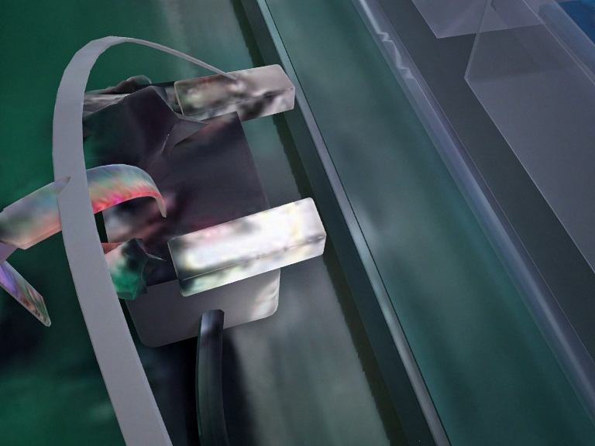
Q1. which is nearer, the grey cable at (134, 408) or point (156, 137)
Options: point (156, 137) | the grey cable at (134, 408)
A1. the grey cable at (134, 408)

Q2. Tell me the distance between the camera and point (128, 361).
Options: 7 cm | 2 cm | 3 cm | 15 cm
A2. 7 cm

Q3. Does point (256, 294) or point (85, 286) sit farther from the camera?
Options: point (85, 286) | point (256, 294)
A3. point (256, 294)

Q4. I want to know how far point (300, 247) is from the grey cable at (134, 408).
Options: 7 cm | 3 cm
A4. 7 cm

Q5. What's the 3D distance point (85, 286) to point (146, 240)?
Options: 2 cm | 5 cm | 9 cm | 3 cm
A5. 5 cm

Q6. Now find how far point (128, 361) is from point (156, 137).
Options: 4 cm | 2 cm | 15 cm | 8 cm
A6. 8 cm

Q7. Give the depth of point (300, 247) relative to the camera.
Options: 13 cm | 7 cm
A7. 13 cm

Q8. What's the depth to point (146, 240)?
Options: 13 cm | 23 cm
A8. 13 cm

